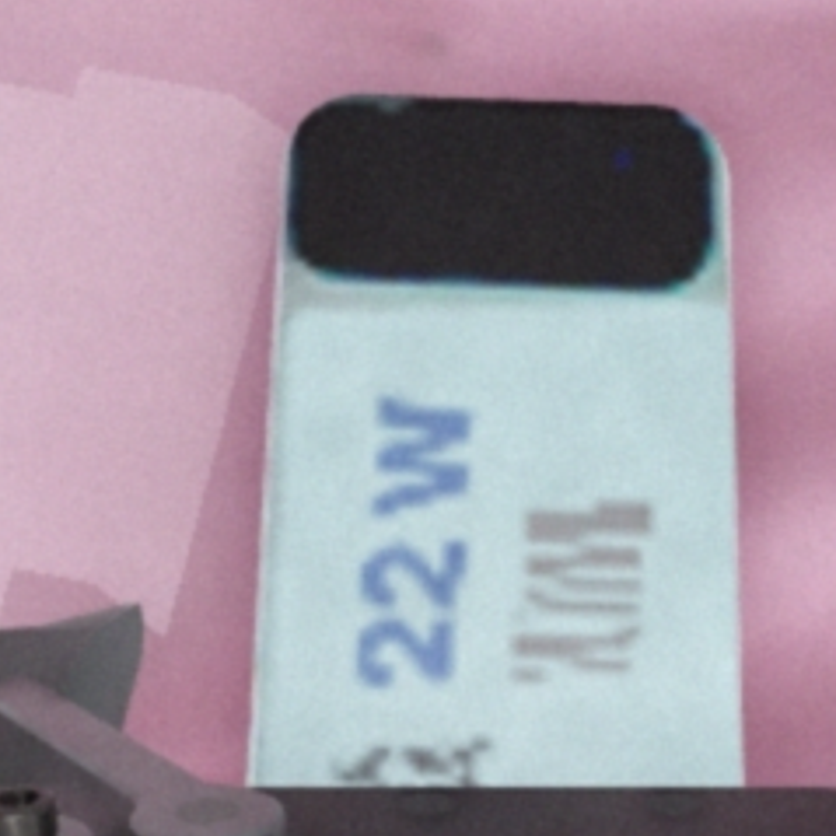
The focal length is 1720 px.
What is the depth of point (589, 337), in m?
0.251
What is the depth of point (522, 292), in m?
0.253
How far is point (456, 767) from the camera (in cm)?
23.3
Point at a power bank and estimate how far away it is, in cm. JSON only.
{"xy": [424, 306], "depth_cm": 25.2}
